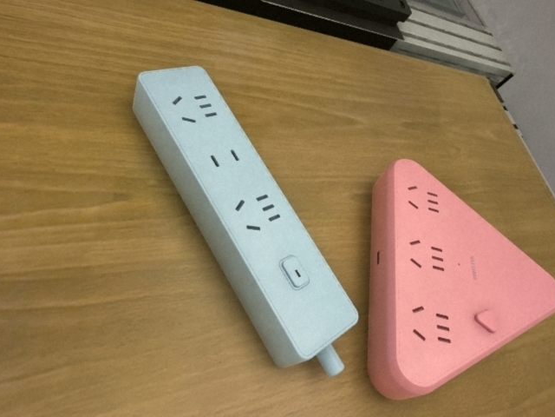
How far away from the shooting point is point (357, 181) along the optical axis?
0.286m

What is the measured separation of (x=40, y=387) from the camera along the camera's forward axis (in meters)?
0.155

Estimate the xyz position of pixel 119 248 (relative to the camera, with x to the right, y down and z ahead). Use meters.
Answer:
(-0.078, 0.020, 0.192)

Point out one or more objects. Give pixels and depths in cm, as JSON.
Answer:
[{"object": "pink triangular power strip", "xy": [467, 268], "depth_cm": 22.9}, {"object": "light blue long power strip", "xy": [206, 137], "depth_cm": 21.0}]

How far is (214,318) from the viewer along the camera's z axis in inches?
7.69

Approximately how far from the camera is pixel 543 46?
475 mm

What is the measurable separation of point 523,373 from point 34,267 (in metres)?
0.305

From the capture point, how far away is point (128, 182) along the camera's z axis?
0.211 meters

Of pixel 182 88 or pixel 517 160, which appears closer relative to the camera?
pixel 182 88

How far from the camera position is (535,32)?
483 mm

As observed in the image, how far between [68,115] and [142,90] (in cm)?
4.4

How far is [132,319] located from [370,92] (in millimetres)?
275

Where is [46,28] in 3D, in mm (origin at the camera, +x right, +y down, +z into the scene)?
(-139, -108, 236)

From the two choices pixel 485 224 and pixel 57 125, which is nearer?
pixel 57 125

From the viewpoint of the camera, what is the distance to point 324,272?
20.0 cm

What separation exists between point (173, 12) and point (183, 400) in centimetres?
26.1

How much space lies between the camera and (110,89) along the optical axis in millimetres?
234

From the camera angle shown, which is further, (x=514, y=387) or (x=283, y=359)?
(x=514, y=387)
